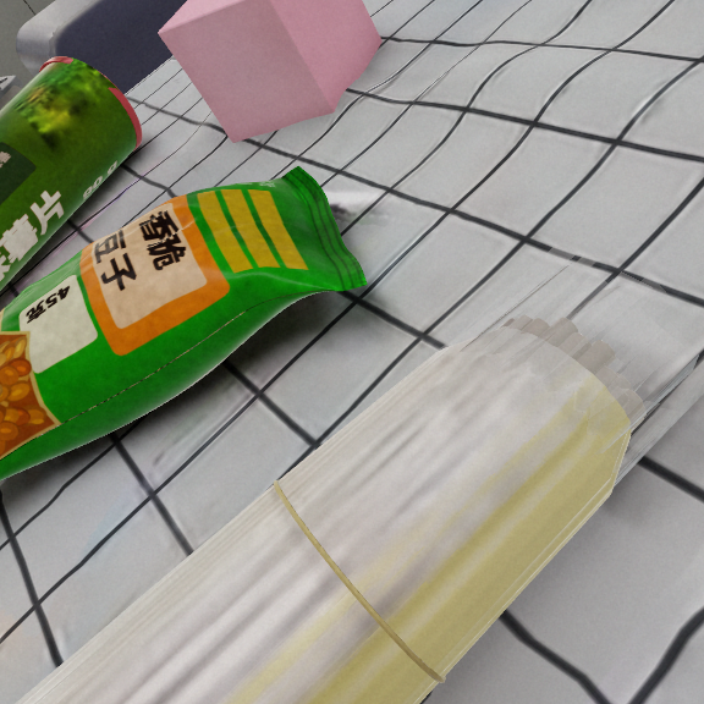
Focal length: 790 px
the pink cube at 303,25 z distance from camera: 36.6 cm
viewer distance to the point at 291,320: 28.9 cm
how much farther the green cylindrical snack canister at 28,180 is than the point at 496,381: 25.2 cm
